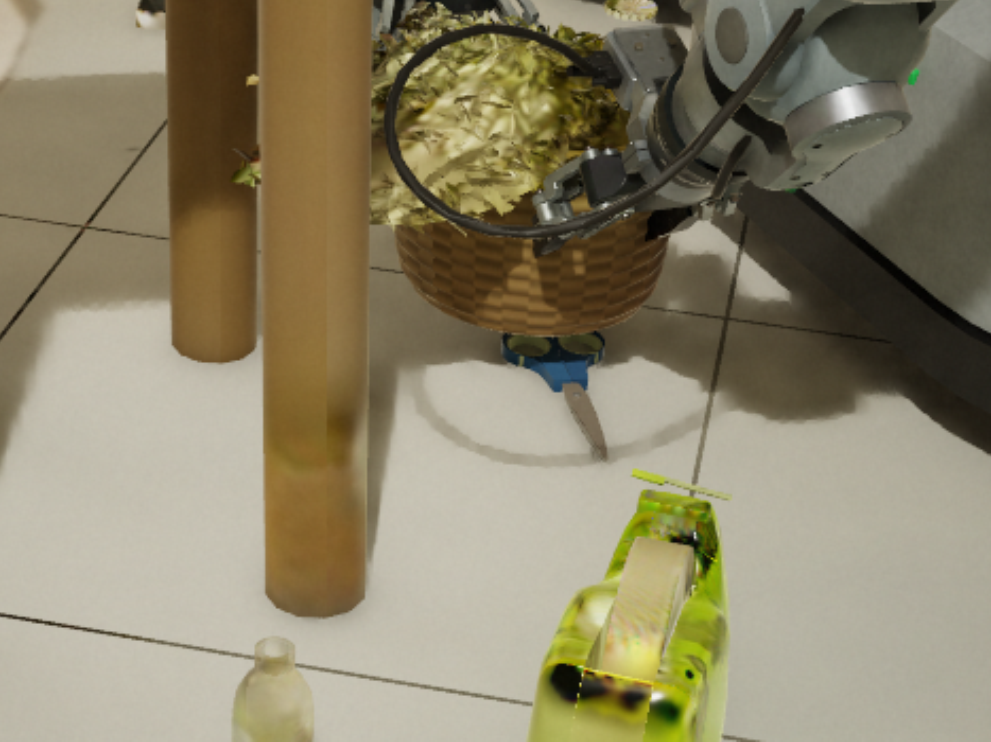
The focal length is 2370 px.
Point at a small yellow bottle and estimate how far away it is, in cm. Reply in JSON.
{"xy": [279, 685], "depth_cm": 104.1}
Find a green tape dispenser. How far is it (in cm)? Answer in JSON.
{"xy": [667, 656], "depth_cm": 104.0}
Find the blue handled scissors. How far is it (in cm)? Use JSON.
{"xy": [557, 369], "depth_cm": 144.9}
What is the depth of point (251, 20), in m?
1.355
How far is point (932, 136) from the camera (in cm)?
136.2
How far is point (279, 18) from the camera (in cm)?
108.5
